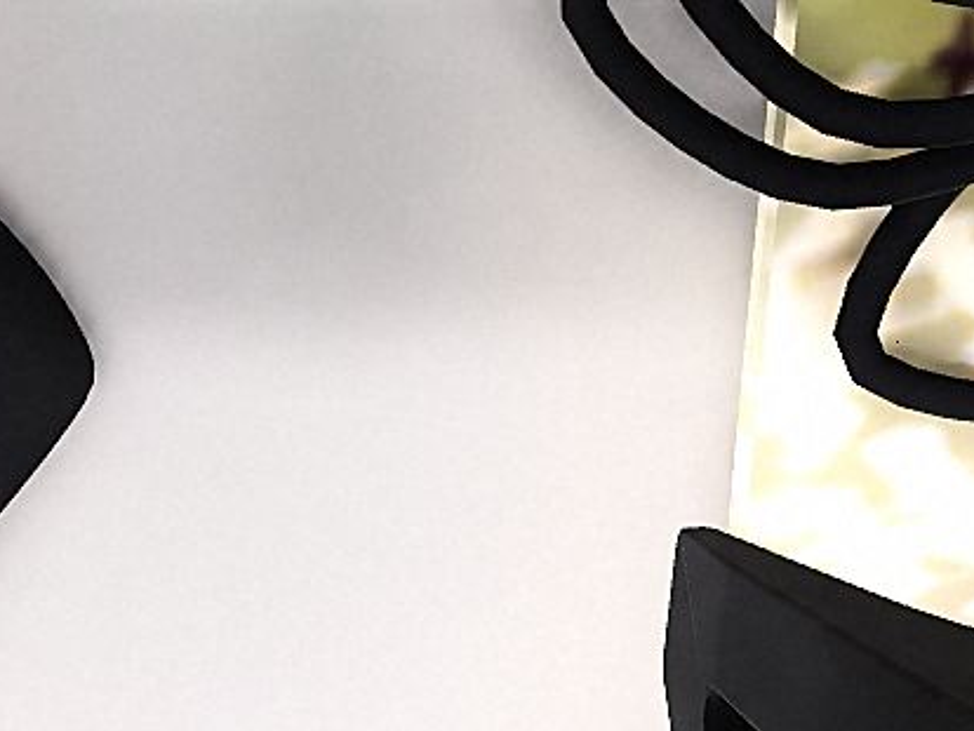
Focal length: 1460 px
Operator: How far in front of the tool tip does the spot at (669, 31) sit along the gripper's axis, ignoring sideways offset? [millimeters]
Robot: It's 71 mm.
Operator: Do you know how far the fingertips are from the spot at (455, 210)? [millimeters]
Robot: 74 mm in a straight line.
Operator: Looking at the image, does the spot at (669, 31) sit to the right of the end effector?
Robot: Yes
